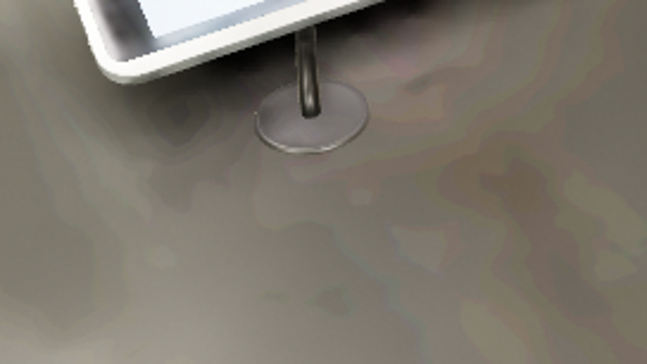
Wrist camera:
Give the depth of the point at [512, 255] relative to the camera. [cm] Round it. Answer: 34 cm
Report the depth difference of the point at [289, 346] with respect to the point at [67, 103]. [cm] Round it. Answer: -13 cm
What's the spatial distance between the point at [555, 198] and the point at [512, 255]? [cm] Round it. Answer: 4 cm
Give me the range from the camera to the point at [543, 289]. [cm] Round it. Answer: 33 cm
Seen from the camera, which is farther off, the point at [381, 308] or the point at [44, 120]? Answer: the point at [44, 120]
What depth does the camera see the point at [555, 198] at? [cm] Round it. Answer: 36 cm
